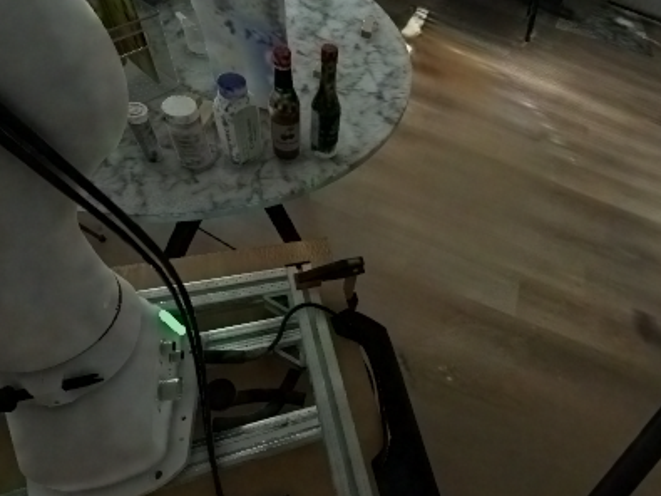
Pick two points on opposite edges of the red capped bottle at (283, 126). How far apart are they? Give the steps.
Real size: about 14.7 cm
Edge pixels: (282, 70), (285, 160)
Size in the image = sqrt((285 - 282)^2 + (160 - 70)^2) = 90 px
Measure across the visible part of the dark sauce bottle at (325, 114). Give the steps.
Real size: about 15.3 cm
Edge pixels: (323, 157), (328, 65)
Size in the image = sqrt((328 - 323)^2 + (157 - 65)^2) = 92 px
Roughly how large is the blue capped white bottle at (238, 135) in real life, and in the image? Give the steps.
Real size: about 10.8 cm
Edge pixels: (235, 100), (242, 165)
Size in the image = sqrt((242 - 235)^2 + (165 - 100)^2) = 65 px
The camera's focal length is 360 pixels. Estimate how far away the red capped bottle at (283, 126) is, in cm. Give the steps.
Distance = focal length * real size / size in the image = 360 * 14.7 / 90 = 58.8 cm
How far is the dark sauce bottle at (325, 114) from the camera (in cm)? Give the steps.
Distance = focal length * real size / size in the image = 360 * 15.3 / 92 = 59.9 cm
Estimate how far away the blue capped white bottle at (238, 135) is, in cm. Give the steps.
Distance = focal length * real size / size in the image = 360 * 10.8 / 65 = 59.8 cm
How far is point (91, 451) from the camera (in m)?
0.316
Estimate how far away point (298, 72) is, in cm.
76.7
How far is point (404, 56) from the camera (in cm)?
87.5
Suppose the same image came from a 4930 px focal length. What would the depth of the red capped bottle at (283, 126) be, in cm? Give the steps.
Distance = focal length * real size / size in the image = 4930 * 14.7 / 90 = 805.2 cm
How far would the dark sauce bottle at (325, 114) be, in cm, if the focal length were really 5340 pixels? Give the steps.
Distance = focal length * real size / size in the image = 5340 * 15.3 / 92 = 888.1 cm
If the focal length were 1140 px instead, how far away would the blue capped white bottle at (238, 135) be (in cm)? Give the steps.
Distance = focal length * real size / size in the image = 1140 * 10.8 / 65 = 189.4 cm
